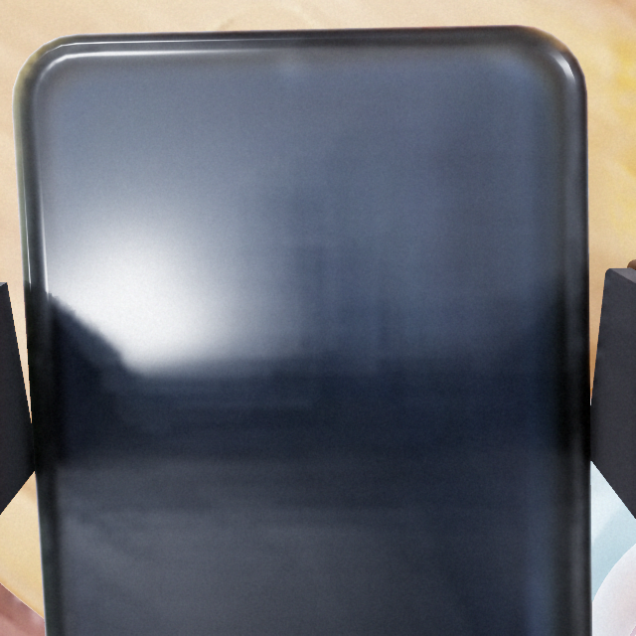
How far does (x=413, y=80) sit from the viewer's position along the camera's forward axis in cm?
9.2

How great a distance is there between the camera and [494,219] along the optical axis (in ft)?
0.307

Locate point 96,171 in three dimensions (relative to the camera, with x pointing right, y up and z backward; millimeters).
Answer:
(-31, 20, -93)

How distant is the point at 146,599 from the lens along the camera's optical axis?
9.7 cm

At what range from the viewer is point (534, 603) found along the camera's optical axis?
0.319 ft

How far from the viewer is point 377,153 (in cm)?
9.3

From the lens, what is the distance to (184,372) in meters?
0.095

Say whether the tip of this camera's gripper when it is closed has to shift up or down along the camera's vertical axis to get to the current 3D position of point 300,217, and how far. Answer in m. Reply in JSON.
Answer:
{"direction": "up", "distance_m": 0.022}

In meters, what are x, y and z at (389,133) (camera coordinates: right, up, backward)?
(0.010, 0.026, -0.093)

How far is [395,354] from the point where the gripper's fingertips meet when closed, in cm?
1.2

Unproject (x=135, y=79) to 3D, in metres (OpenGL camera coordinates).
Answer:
(-0.025, 0.033, -0.092)

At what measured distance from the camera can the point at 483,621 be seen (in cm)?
9.7

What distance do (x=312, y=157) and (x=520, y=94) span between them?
0.099 ft

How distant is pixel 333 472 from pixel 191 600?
2.8cm

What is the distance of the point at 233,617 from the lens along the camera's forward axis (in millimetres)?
97

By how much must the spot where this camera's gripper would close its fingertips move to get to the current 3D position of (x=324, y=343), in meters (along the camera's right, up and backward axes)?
(0.002, 0.004, 0.000)

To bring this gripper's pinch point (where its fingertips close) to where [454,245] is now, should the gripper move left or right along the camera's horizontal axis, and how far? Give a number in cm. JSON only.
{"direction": "right", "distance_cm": 2.0}

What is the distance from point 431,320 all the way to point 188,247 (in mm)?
36

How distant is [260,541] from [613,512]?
0.175 meters

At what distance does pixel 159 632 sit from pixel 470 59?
3.66 inches

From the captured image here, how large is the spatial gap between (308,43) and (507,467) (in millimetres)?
66

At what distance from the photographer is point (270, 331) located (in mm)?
95
